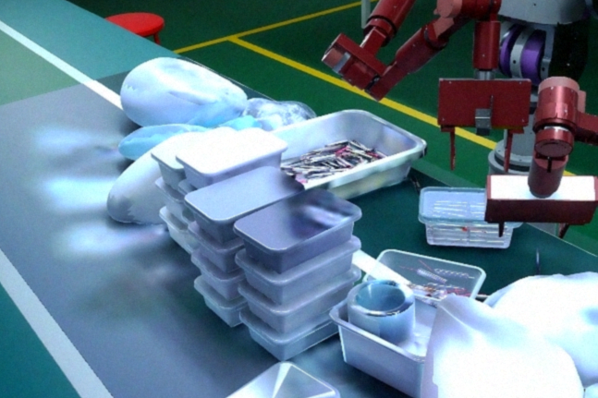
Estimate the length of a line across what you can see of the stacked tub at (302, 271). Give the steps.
Physical size: about 16.2 cm
Edge pixels: (246, 278), (351, 265)
Apparent size = sqrt((351 - 246)^2 + (278 - 265)^2) = 106 px
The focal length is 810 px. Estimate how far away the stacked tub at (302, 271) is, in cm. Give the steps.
Depth = focal length * physical size / apparent size = 810 * 16.2 / 106 = 123.8 cm
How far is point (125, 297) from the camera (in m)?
1.420
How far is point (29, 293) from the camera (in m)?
1.456
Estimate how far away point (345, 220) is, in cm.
118.1
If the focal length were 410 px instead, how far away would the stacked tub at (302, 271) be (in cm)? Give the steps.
Depth = focal length * physical size / apparent size = 410 * 16.2 / 106 = 62.7 cm
